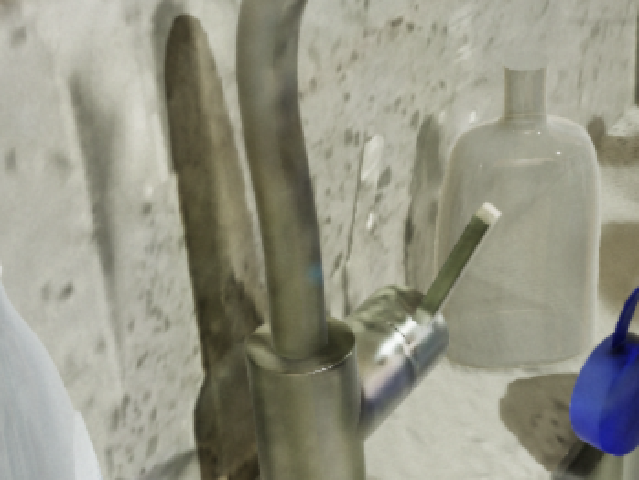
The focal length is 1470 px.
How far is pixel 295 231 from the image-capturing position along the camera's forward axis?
0.621 meters

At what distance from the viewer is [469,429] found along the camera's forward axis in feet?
2.552

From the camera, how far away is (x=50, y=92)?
1.866 ft

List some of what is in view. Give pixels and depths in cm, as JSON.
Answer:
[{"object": "faucet", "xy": [303, 460], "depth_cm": 66.5}]

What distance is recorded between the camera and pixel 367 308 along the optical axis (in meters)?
0.724

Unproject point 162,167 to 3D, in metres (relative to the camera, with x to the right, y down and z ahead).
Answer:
(-0.067, -0.031, 0.637)

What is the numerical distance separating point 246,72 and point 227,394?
19.2cm

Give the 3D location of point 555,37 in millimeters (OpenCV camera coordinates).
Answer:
(156, -133, 960)

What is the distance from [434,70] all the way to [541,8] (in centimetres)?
13.9

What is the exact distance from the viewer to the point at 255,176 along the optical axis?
61.4cm

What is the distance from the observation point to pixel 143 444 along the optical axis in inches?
26.33

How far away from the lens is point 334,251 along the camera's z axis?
2.545 ft

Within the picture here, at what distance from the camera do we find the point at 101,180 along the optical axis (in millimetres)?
605
